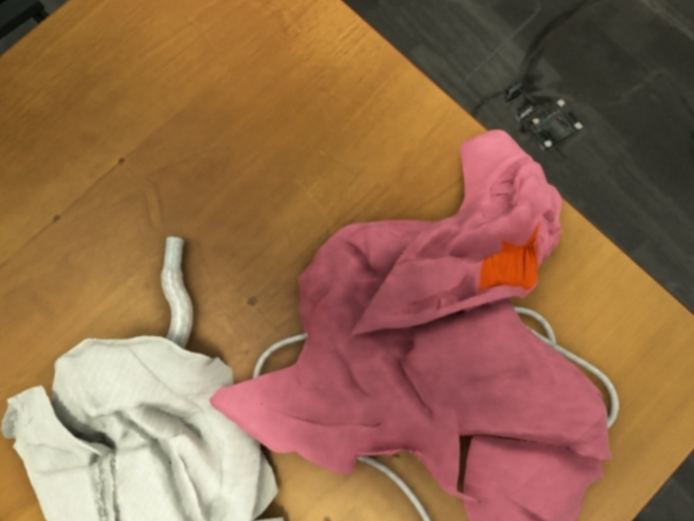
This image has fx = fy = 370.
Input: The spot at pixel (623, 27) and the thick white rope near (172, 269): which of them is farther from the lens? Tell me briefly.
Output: I'd go with the spot at pixel (623, 27).
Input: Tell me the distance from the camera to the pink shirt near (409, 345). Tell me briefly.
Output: It's 236 mm away.
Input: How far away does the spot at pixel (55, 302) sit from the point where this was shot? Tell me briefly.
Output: The spot at pixel (55, 302) sits about 275 mm away.
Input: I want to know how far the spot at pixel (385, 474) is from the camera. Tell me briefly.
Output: I'd say 249 mm.
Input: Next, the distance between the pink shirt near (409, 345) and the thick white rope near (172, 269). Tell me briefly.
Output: I'd say 175 mm.
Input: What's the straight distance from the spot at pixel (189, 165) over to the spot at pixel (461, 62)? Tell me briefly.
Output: My estimate is 1273 mm.
